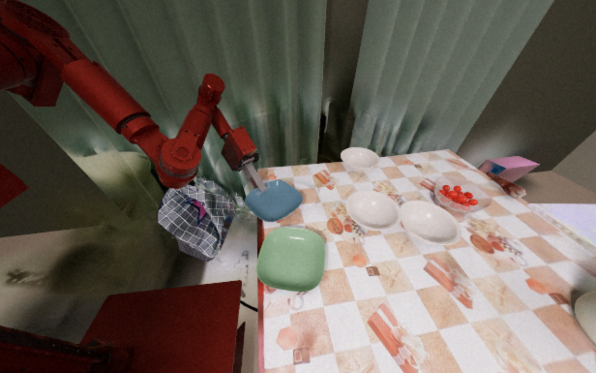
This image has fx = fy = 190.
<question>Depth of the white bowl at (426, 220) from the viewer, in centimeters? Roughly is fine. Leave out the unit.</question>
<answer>50</answer>
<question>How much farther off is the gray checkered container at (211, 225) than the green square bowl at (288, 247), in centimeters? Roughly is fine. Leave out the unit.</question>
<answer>57</answer>
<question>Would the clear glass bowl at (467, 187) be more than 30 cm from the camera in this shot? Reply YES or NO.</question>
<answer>YES.</answer>
